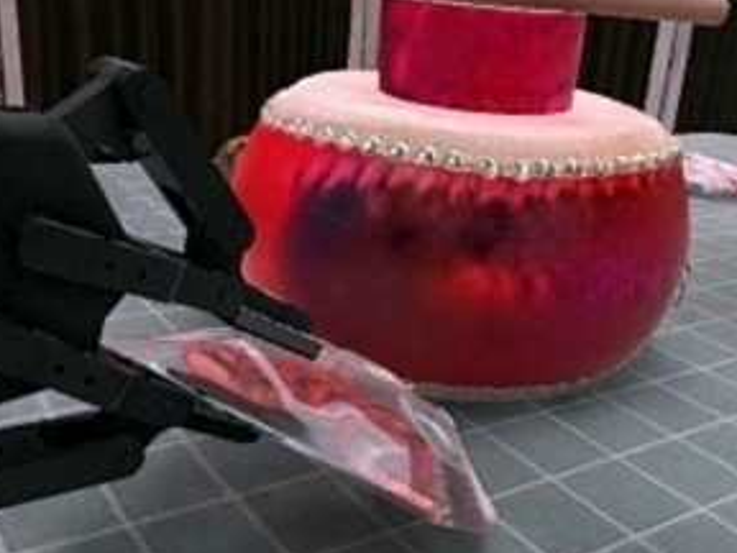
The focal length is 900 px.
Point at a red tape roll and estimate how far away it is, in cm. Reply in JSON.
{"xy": [443, 75], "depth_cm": 41.7}
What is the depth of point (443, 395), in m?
0.425
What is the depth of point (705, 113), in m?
1.626
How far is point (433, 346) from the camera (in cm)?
39.8
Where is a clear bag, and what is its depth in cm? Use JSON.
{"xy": [356, 421], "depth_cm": 28.2}
